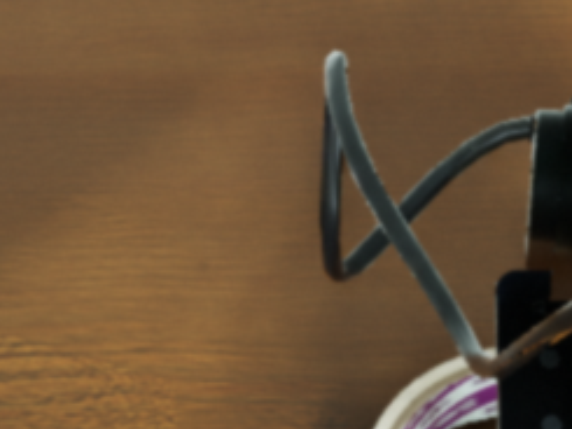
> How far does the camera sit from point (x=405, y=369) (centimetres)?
Point (x=405, y=369) has a depth from the camera of 188 cm.
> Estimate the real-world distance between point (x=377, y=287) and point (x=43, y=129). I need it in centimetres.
The distance from point (x=377, y=287) to point (x=43, y=129) is 10 cm.
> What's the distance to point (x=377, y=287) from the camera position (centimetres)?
The distance from the camera to point (x=377, y=287) is 189 cm.
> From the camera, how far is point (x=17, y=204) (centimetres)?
The camera's distance to point (x=17, y=204) comes out to 190 cm.
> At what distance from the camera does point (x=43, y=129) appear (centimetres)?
The depth of point (x=43, y=129) is 191 cm.
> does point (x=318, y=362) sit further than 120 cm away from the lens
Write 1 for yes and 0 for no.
1
